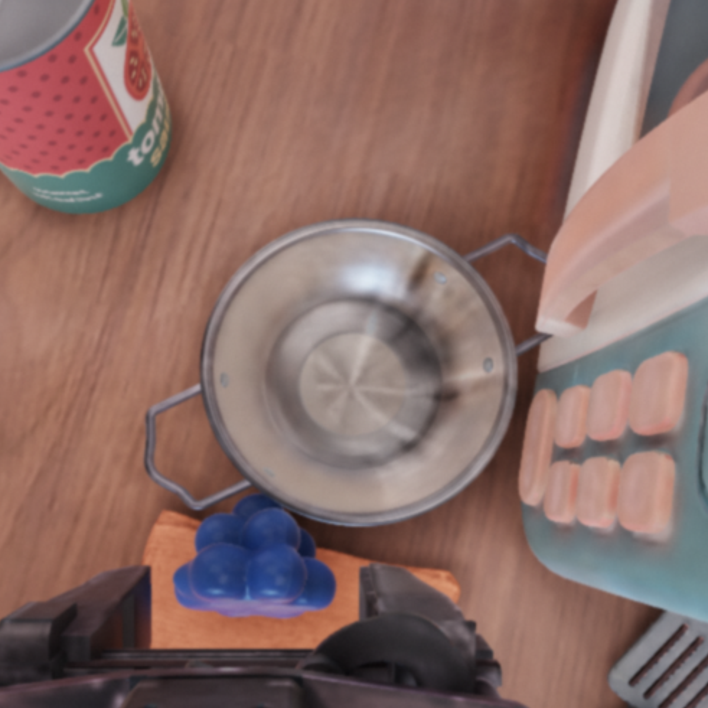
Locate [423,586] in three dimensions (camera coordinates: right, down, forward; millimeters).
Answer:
(15, 51, 141)

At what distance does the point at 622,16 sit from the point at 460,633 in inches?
8.97

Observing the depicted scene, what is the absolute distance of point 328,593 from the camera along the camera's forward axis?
0.607 ft

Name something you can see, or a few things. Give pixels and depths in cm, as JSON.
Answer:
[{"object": "tomato can", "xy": [19, 41], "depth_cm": 17.4}, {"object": "blue fruit", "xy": [247, 542], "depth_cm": 18.2}, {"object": "silver pot", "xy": [372, 392], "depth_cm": 23.4}]

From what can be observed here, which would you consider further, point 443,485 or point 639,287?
point 443,485

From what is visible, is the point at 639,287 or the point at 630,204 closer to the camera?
the point at 630,204

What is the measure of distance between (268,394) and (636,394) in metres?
0.12

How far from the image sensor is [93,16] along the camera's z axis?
173 millimetres

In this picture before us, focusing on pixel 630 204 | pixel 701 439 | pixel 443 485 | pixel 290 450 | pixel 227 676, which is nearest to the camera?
pixel 227 676

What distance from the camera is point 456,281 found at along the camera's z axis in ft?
0.72

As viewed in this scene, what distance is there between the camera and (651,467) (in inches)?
5.46

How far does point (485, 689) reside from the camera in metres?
0.11

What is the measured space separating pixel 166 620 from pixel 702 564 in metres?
0.16

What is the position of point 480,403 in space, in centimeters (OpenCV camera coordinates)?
(4.1, 1.7, 21.8)

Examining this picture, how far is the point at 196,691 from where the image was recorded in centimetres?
9.2

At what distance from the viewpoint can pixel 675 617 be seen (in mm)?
217

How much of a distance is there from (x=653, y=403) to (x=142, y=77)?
173mm

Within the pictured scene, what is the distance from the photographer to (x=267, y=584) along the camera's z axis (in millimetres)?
170
